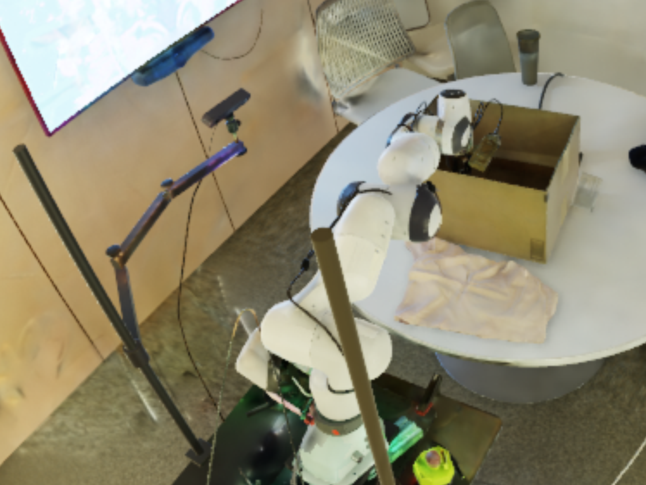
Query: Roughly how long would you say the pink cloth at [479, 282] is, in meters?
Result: 0.41
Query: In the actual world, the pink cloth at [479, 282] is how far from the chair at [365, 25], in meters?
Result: 1.83
